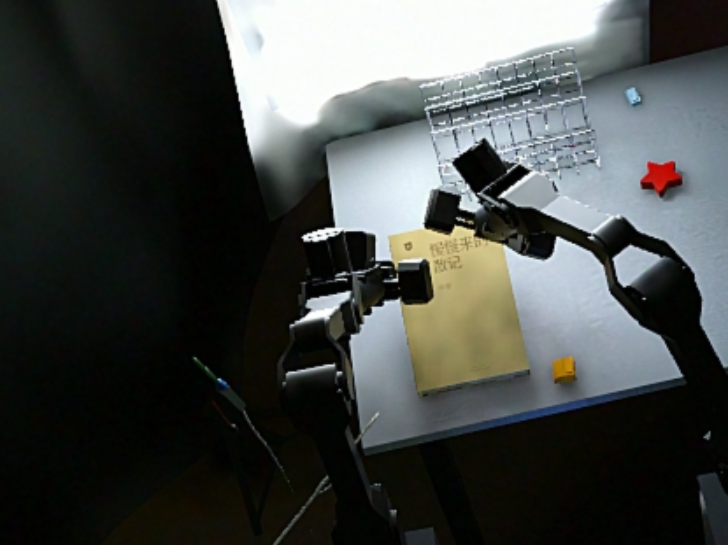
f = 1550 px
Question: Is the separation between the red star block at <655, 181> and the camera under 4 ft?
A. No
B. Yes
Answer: A

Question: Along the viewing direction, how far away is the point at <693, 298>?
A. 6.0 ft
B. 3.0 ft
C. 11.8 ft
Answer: A

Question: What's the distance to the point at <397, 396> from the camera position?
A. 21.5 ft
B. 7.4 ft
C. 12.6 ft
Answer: B

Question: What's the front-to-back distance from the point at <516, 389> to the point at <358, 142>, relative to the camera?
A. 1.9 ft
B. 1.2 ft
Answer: B

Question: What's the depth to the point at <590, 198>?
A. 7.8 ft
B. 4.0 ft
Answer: A

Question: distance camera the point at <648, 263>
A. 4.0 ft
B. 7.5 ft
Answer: B

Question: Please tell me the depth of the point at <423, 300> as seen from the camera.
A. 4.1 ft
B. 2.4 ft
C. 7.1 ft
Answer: C

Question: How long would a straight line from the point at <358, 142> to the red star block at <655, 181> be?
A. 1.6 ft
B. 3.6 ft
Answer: A

